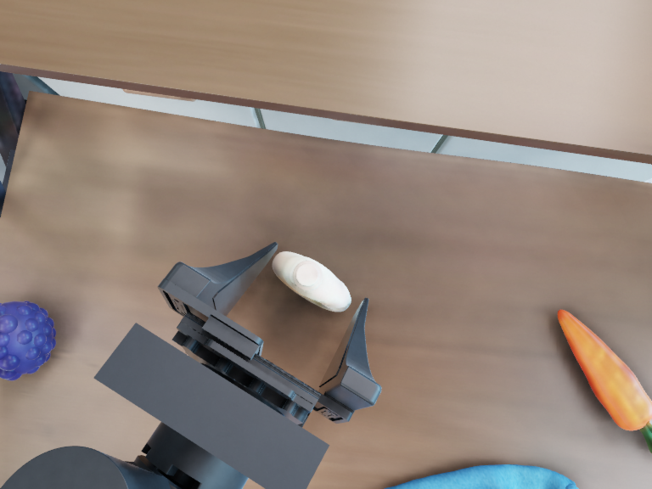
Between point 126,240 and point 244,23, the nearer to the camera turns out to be point 244,23.
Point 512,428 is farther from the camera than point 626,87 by 9 cm.
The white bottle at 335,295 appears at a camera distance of 33 cm.
